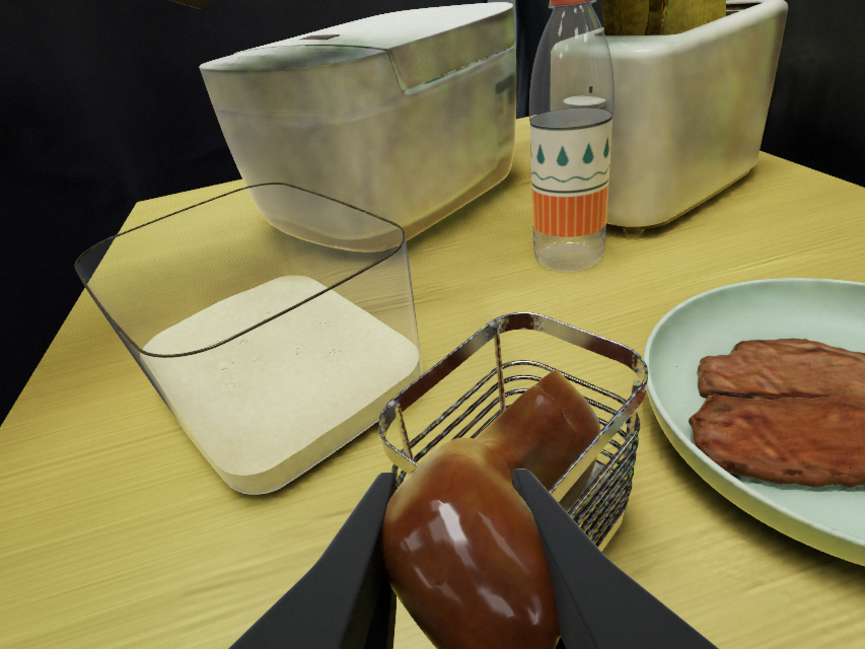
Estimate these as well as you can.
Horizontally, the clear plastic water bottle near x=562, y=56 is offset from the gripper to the right.
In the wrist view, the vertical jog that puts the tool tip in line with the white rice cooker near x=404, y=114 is 29 mm up.
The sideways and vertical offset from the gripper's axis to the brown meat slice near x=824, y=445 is 194 mm to the right and 97 mm down.
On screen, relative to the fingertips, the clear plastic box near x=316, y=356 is higher.
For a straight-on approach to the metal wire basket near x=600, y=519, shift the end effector 67 mm to the right and 95 mm down.
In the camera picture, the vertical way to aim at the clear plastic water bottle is up.
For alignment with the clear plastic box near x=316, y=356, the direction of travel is left.
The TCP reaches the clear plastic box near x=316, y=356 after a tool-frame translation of 66 mm to the left, 65 mm down and 161 mm forward.
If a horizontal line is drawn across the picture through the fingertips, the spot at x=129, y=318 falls above it.
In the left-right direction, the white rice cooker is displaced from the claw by 30 mm to the left.
